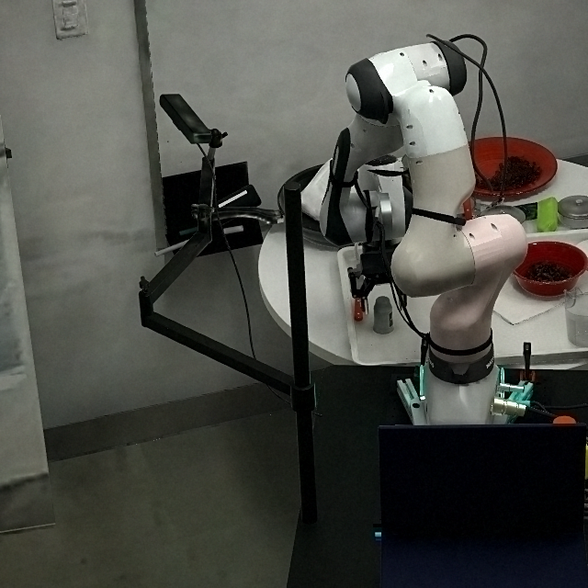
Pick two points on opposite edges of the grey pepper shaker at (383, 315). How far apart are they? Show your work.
Actual size ~ 7.9 cm
Opposite edges: (383, 295), (383, 334)
Size in pixels = 334 - 295 = 39 px
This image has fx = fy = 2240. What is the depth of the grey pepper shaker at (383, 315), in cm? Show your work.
Distance from the camera = focal length * actual size / size in pixels = 2240 * 7.9 / 39 = 453.7 cm
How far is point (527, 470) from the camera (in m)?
3.587
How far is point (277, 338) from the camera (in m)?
5.419
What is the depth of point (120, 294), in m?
5.221
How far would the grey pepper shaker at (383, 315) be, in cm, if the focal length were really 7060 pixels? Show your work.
Distance from the camera = focal length * actual size / size in pixels = 7060 * 7.9 / 39 = 1430.1 cm
